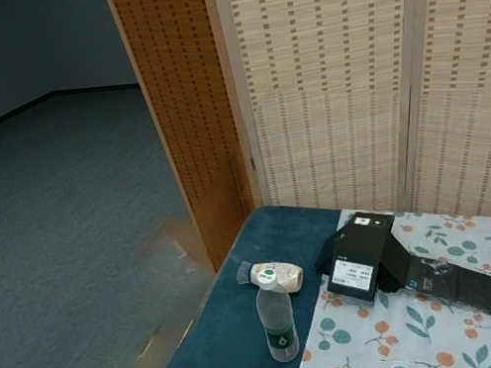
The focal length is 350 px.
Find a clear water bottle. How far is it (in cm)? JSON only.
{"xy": [277, 325], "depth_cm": 60.5}
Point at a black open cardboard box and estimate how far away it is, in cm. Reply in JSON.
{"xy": [379, 262], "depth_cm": 72.7}
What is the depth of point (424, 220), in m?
0.929
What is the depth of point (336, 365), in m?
0.657
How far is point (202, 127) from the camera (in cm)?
115.8
